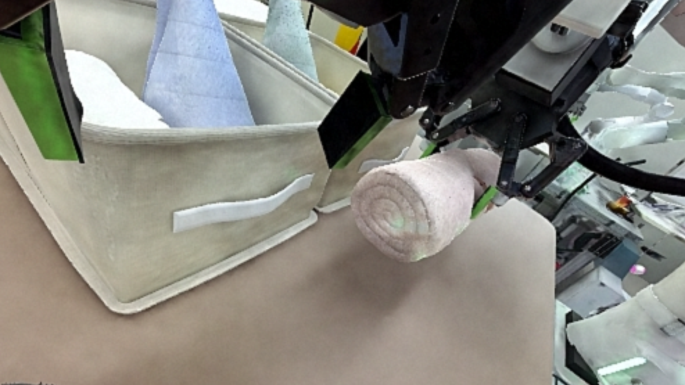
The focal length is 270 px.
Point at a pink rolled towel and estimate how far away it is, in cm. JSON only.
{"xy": [406, 213], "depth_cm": 20.1}
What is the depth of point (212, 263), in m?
0.25
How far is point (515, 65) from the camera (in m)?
0.21
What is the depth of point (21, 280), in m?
0.19
